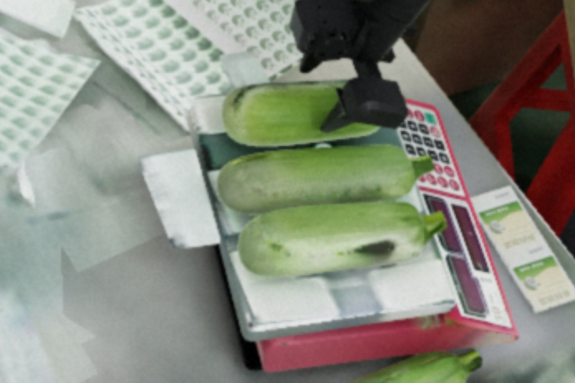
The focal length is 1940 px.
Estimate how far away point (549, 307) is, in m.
2.08
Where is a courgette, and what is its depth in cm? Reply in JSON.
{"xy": [362, 236], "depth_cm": 190.7}
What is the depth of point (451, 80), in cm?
325.2
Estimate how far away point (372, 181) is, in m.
1.96
